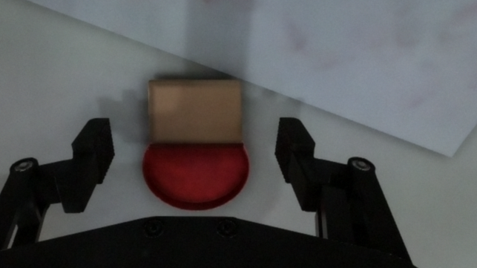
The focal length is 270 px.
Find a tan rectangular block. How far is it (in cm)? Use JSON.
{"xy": [200, 122], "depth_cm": 13.1}
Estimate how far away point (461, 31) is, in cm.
13.8
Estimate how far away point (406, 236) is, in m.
0.197
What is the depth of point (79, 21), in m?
0.138
